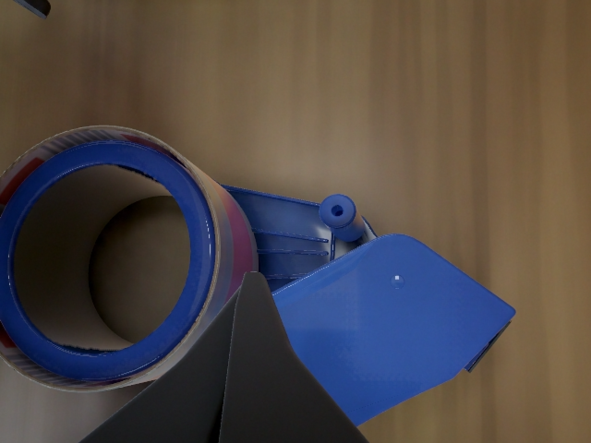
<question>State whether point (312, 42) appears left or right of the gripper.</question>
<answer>Right</answer>
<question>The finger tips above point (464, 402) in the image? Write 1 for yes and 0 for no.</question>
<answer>1</answer>
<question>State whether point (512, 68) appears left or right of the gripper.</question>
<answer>Right</answer>
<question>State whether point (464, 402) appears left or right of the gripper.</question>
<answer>Right</answer>
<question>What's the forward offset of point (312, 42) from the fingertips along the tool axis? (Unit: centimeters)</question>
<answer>14.2 cm</answer>
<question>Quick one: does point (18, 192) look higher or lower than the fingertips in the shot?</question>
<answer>Higher</answer>
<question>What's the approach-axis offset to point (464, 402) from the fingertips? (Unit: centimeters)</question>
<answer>4.9 cm</answer>
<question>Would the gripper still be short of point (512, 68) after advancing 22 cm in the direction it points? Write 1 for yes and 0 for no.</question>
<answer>0</answer>
